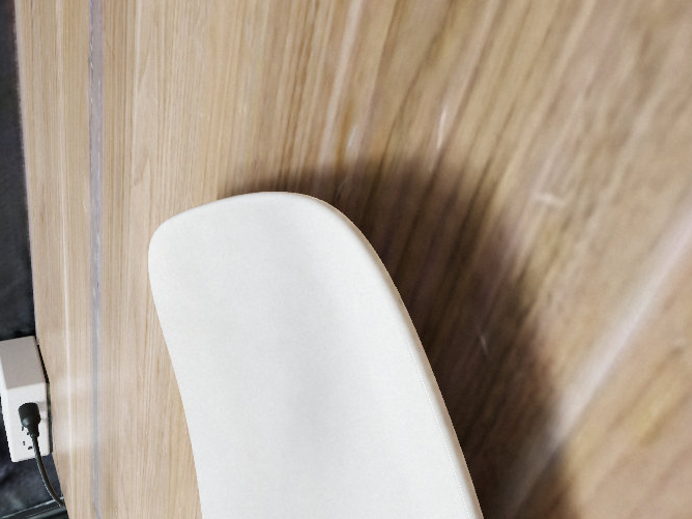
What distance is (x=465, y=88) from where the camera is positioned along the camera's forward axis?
0.187 meters

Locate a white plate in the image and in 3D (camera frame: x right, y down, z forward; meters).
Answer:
[343, 447], at (-0.001, 0.053, 0.258)

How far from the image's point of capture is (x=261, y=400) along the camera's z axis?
31.0cm

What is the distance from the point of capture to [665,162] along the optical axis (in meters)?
0.144

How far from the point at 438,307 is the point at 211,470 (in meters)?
0.178

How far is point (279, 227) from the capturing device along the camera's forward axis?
9.59 inches

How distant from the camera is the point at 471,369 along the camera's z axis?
0.203 metres

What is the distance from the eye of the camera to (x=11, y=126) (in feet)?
2.667

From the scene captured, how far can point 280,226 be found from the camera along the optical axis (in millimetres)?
242

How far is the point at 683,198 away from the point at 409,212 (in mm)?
82

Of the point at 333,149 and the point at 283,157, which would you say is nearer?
the point at 333,149

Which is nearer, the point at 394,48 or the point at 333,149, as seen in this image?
the point at 394,48

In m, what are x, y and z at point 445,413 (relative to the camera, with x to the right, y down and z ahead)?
(0.019, 0.029, 0.171)

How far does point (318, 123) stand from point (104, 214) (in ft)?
1.052

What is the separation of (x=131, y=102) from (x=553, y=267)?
0.309 metres

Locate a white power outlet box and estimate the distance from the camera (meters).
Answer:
(20, 426), 0.989 meters

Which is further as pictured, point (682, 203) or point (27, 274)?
point (27, 274)

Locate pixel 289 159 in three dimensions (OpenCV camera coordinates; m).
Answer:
(-0.017, -0.030, 0.273)

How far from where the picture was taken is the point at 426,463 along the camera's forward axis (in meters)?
0.196
